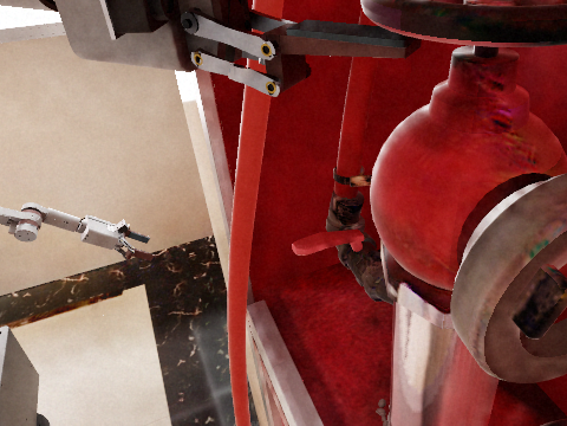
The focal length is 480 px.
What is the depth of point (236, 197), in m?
0.42
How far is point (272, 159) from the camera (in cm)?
49.0
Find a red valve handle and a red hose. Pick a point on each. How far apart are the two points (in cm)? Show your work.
Red valve handle: pixel (315, 244), depth ~ 41.1 cm
Red hose: pixel (253, 148), depth ~ 38.7 cm
Difference across the image ~ 9.2 cm
Depth difference = 41.1 - 38.7 = 2.4 cm
Distance = sqrt(difference across the image**2 + depth difference**2) = sqrt(9.2**2 + 2.4**2) = 9.5 cm
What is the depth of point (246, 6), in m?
0.25
